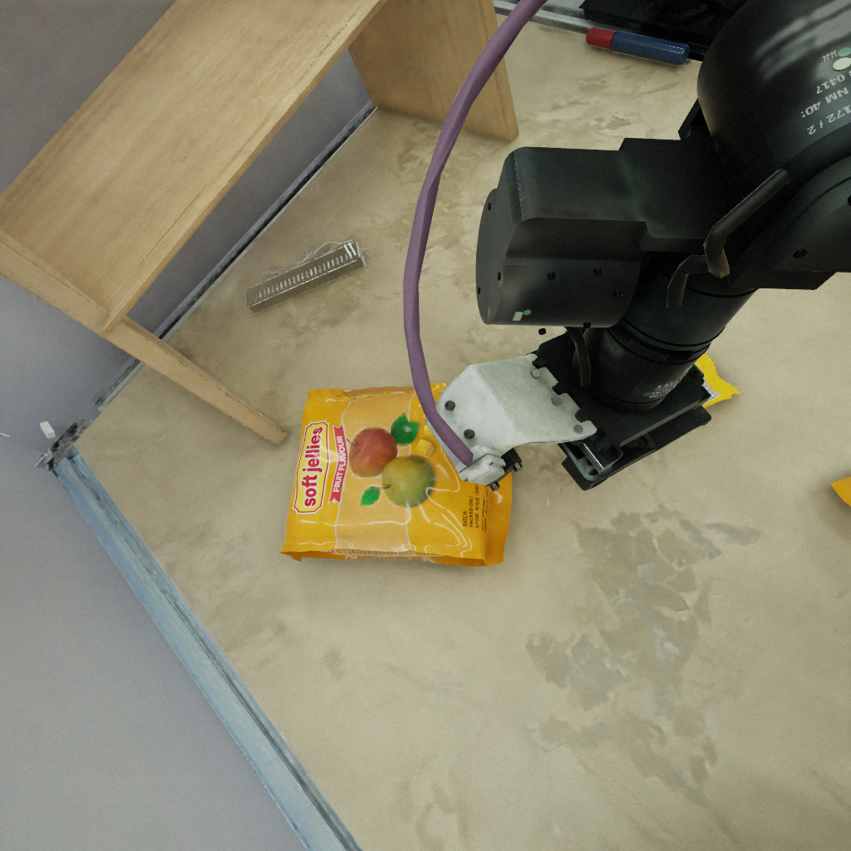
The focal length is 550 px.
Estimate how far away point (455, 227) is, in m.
0.550
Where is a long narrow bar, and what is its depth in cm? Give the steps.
Pixel: (296, 279)
Edges: (245, 296), (358, 247)
Size in the image = sqrt((358 - 245)**2 + (296 - 247)**2) = 123 px
Actual size ~ 13.2 cm
Depth = focal length * actual size / size in the image = 550 * 13.2 / 123 = 59.0 cm
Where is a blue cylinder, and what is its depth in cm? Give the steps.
Pixel: (680, 56)
Edges: (610, 40), (688, 56)
Size in the image = sqrt((688 - 610)**2 + (56 - 40)**2) = 80 px
Actual size ~ 7.8 cm
Depth = focal length * actual size / size in the image = 550 * 7.8 / 80 = 53.6 cm
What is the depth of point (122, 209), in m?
0.373
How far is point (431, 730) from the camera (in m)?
0.385
